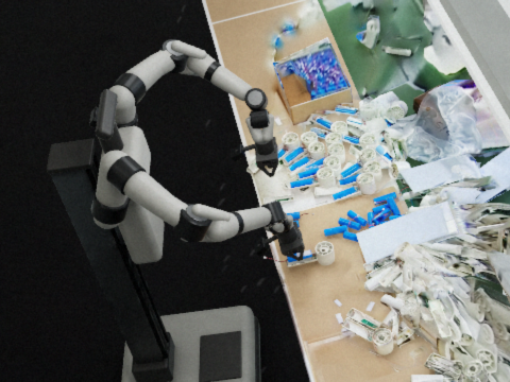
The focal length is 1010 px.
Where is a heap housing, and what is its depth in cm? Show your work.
Pixel: (412, 310)
Edge pixels: (407, 338), (411, 302)
Span in the image = √((411 − 407)² + (338 − 302)²) = 36 px
Real span ≈ 10.4 cm
Distance = focal length × real span / span in the image = 1010 × 10.4 / 36 = 291.8 cm
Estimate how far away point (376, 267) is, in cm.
298.0
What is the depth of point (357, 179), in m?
3.235
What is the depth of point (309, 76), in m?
3.600
